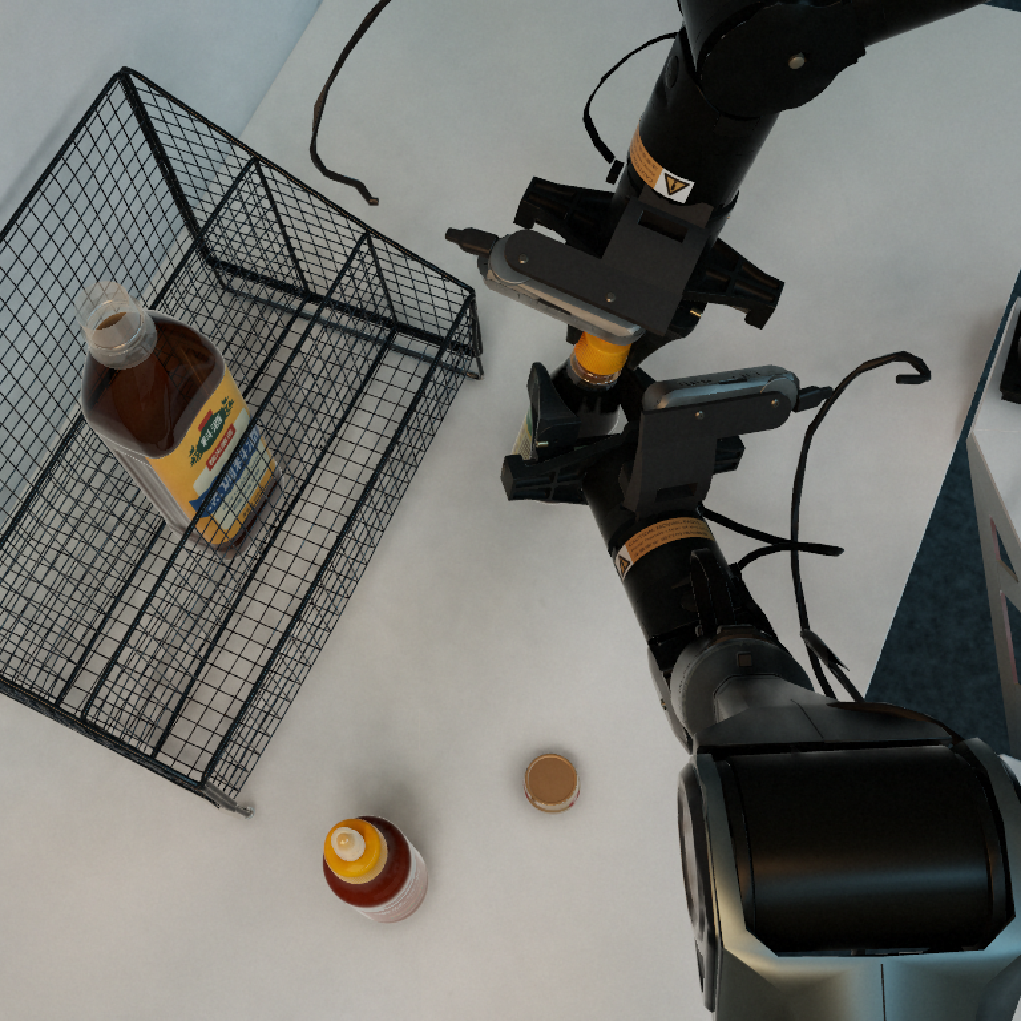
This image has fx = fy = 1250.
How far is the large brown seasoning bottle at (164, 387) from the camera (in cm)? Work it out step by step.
Actual span ≈ 8.3 cm
Endpoints: (101, 438), (216, 348)
Apparent span = √((216 − 101)² + (438 − 348)²) = 146 px
Depth = focal length × actual span ÷ apparent span = 1250 × 8.3 ÷ 146 = 71.1 cm
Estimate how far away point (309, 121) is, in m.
1.04
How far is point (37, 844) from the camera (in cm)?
82.2
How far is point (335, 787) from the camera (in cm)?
80.9
